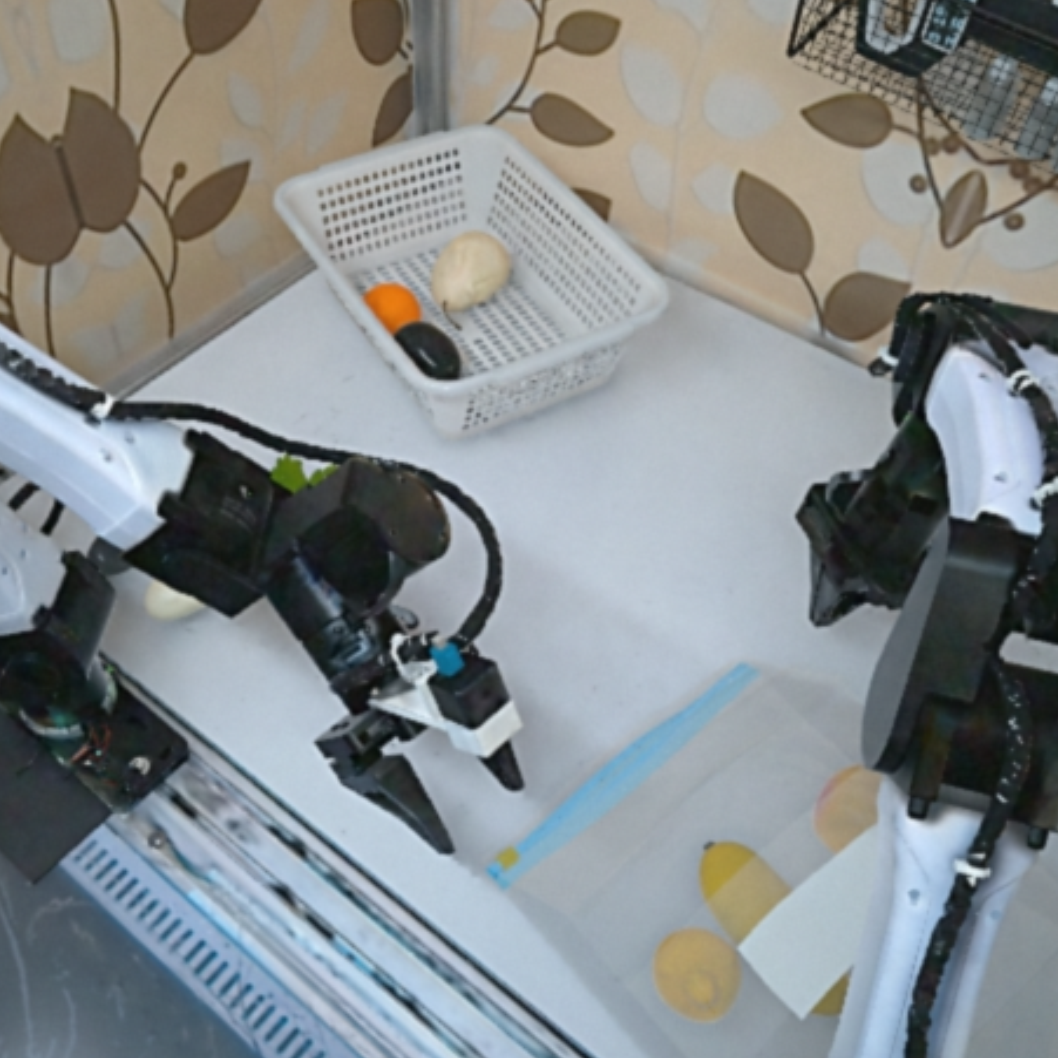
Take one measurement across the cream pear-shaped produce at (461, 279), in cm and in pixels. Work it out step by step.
Actual size ≈ 8.8 cm
Endpoints: (438, 304), (499, 240)
Size in the image = √((499 − 438)² + (304 − 240)²) = 88 px
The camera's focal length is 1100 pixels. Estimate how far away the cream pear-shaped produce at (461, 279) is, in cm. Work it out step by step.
Depth = focal length × actual size ÷ size in the image = 1100 × 8.8 ÷ 88 = 110.0 cm
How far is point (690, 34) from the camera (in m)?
1.030
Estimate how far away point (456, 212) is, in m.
1.184
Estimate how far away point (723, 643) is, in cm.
88.2
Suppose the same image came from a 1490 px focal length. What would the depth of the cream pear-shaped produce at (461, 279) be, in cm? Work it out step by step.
Depth = focal length × actual size ÷ size in the image = 1490 × 8.8 ÷ 88 = 149.0 cm
